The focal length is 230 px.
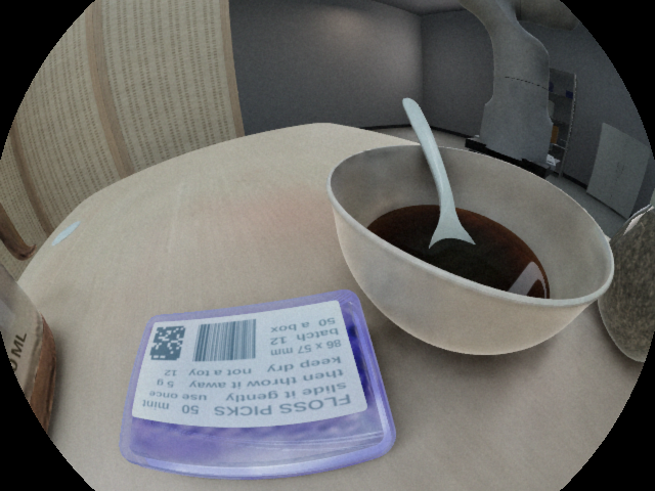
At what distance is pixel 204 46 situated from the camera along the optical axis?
546mm

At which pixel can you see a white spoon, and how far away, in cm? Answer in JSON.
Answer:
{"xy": [447, 214], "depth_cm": 10.3}

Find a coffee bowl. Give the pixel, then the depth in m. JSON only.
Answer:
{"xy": [520, 217], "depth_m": 0.100}

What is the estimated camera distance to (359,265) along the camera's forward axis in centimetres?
6.3

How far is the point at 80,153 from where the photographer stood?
0.460 m

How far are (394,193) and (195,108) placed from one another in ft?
2.947

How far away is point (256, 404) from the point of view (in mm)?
45

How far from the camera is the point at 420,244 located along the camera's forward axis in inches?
4.03

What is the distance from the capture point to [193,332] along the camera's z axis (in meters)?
0.061

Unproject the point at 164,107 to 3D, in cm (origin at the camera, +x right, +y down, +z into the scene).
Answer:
(-59.5, -50.2, 59.8)

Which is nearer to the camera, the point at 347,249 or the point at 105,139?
the point at 347,249

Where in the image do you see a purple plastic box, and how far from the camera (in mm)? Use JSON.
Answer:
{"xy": [281, 414], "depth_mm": 43}

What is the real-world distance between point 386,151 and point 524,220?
3.49 inches

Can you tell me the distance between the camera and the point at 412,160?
12.2cm

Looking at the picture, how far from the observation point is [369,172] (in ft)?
0.372

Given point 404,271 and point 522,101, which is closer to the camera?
point 404,271

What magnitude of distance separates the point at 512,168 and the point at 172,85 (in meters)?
0.977

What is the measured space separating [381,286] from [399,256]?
1.6 cm

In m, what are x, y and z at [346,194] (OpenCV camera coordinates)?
(0.008, -0.022, 0.099)

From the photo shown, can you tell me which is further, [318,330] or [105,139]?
[105,139]
